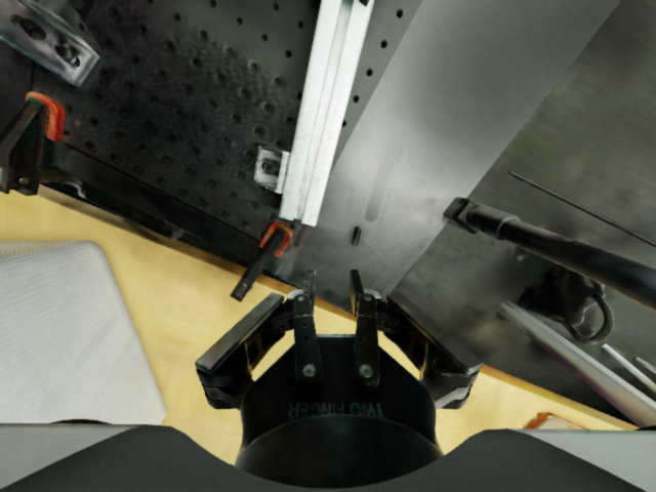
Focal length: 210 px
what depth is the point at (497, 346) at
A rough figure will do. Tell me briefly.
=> Looking through the camera, the point at (497, 346) is about 129cm away.
